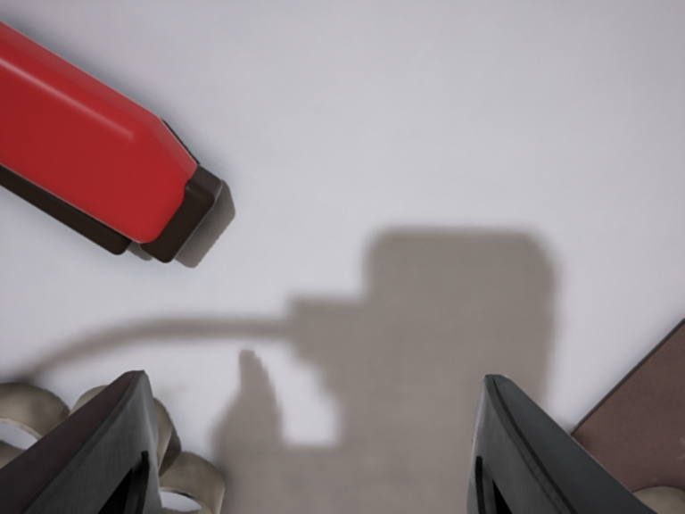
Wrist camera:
Operator: Could you tell me how far apart point (x=119, y=123) and point (x=226, y=252) really are? No need to be exact. Reply in plain English.
Robot: They're about 0.04 m apart.
Operator: Could you tell me how far apart point (x=410, y=393) and point (x=468, y=340) really are? No need to be exact. Reply in plain English.
Robot: They're about 0.02 m apart.
Operator: Could you tell me how far apart point (x=307, y=430) and point (x=191, y=228) really are? No need to be exact. Reply in plain English.
Robot: They're about 0.07 m apart.
